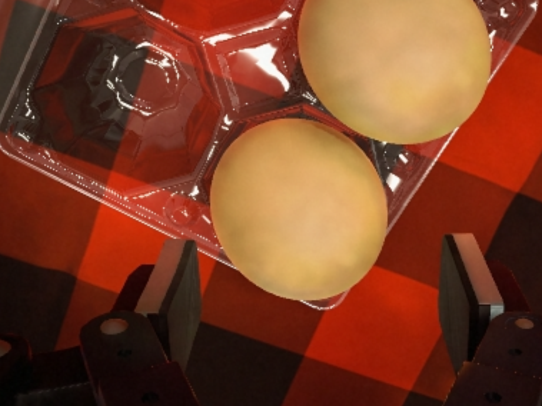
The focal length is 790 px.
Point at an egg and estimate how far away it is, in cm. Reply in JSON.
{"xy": [323, 233], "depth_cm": 18.0}
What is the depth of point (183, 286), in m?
0.161
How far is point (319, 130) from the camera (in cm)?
20.2
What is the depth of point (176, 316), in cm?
15.4
